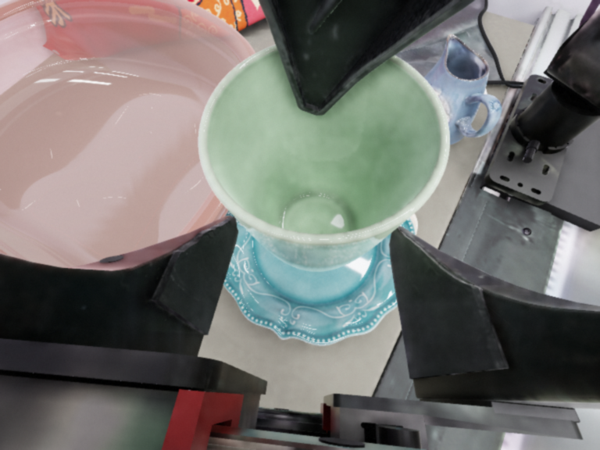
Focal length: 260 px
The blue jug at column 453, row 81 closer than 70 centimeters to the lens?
Yes
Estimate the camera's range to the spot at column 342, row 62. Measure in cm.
9.3 centimeters
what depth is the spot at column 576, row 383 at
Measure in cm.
4.5 centimeters
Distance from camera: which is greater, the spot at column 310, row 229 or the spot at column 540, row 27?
The spot at column 540, row 27
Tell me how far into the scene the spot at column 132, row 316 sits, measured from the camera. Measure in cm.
7.2 centimeters
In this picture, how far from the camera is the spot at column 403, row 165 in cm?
10.7 centimeters
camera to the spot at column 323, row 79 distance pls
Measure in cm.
10.1 centimeters
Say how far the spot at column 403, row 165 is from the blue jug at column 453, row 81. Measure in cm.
27.3 centimeters
